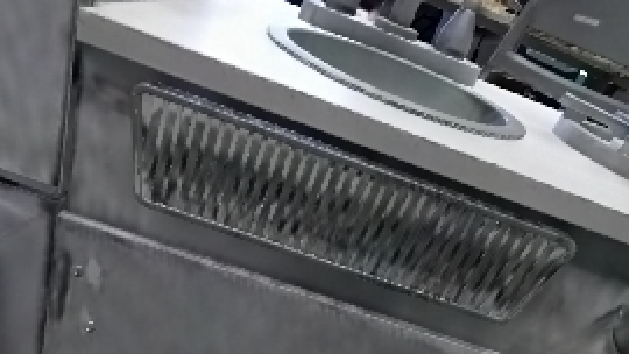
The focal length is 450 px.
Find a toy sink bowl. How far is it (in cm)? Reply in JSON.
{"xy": [415, 87], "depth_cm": 34.2}
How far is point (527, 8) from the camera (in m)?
1.34
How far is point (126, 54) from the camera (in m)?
0.17
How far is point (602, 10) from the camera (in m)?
1.19
